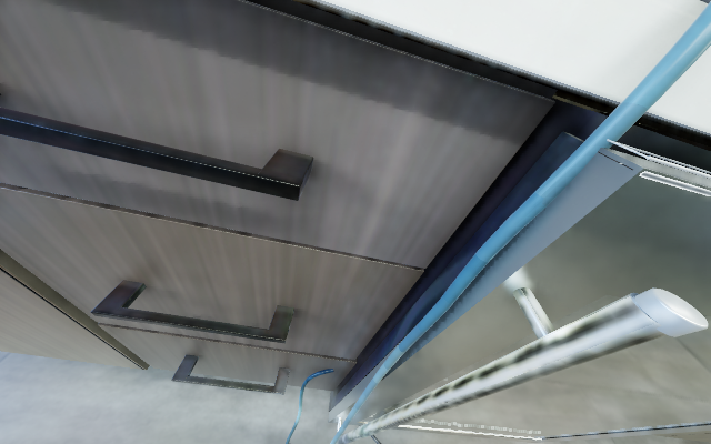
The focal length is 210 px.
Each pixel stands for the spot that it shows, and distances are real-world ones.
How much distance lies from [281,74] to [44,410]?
37.18 inches

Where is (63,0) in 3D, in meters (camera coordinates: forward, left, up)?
(0.100, 0.137, 0.104)

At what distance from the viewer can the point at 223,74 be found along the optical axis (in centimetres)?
11.6

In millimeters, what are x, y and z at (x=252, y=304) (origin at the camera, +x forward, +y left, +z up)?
(287, 138, -111)

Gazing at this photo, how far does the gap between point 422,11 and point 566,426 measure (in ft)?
2.30

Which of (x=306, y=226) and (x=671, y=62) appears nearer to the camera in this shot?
(x=671, y=62)

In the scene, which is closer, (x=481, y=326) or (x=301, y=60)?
(x=301, y=60)

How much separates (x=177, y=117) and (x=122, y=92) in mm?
29

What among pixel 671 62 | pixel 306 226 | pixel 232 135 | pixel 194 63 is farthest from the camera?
pixel 306 226

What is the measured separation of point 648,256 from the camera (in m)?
0.10

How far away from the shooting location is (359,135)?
5.26 inches

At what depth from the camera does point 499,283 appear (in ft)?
0.40

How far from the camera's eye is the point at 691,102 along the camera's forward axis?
0.10 m

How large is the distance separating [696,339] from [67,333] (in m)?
0.80

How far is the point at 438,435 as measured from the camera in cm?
64.2

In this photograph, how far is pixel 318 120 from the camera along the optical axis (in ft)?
0.42

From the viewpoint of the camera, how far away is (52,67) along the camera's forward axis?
118 millimetres
